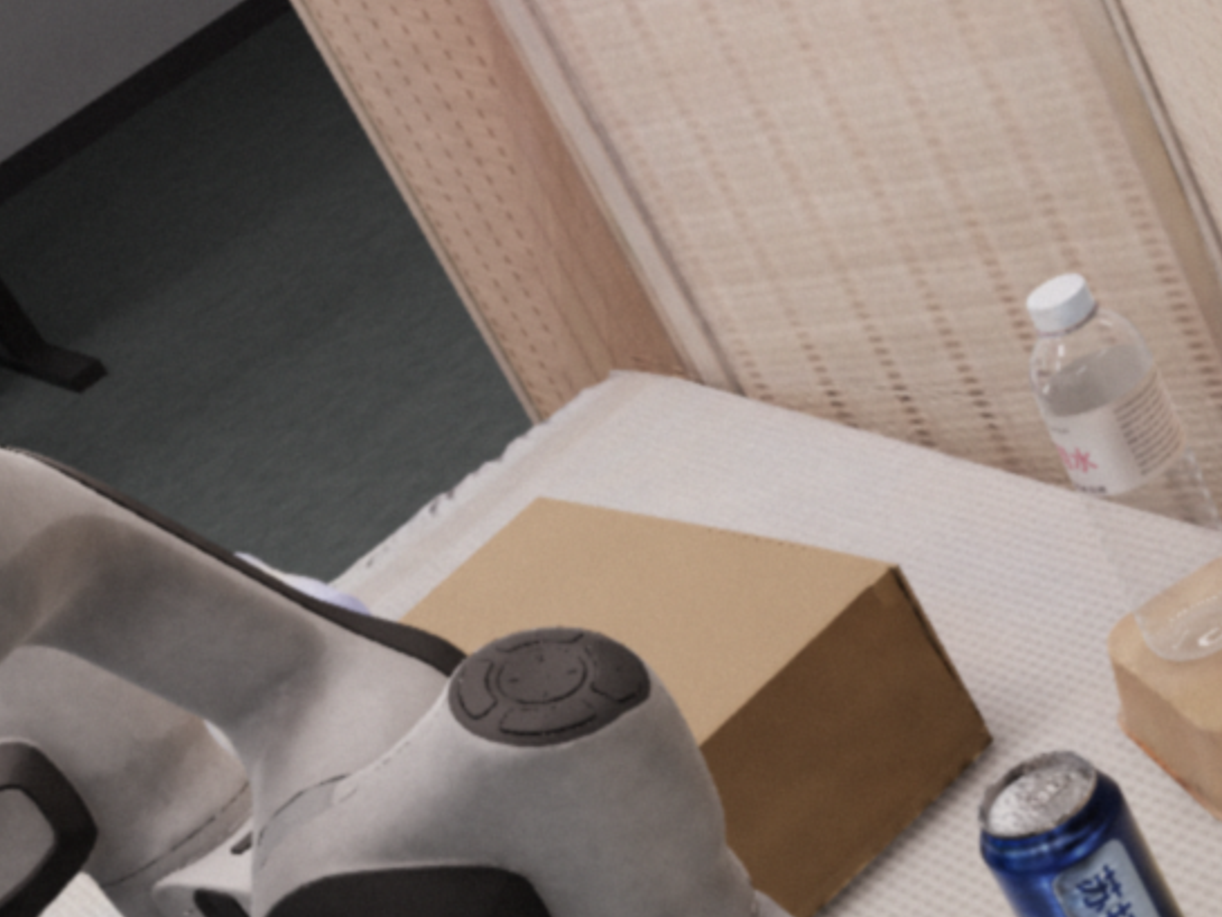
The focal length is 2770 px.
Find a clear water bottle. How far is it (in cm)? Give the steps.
Location: (1176, 604)
Endpoints: (1085, 507), (1194, 459)
Size in the image = √((1194 − 1085)² + (507 − 459)²) = 119 px
Actual size ≈ 5.8 cm
Depth = focal length × actual size ÷ size in the image = 2770 × 5.8 ÷ 119 = 135.0 cm
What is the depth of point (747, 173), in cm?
193.5
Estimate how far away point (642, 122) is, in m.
1.954
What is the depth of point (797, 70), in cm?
184.5
